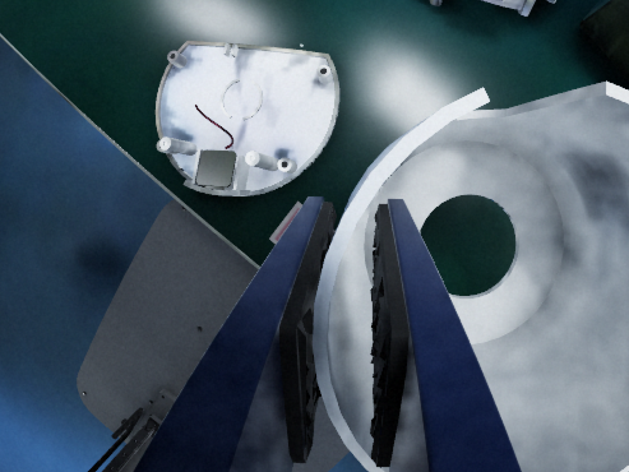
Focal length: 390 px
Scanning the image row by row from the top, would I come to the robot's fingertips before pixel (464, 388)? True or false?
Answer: True
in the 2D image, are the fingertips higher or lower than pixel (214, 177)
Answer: Lower
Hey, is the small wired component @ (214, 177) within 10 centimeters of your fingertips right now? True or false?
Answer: True
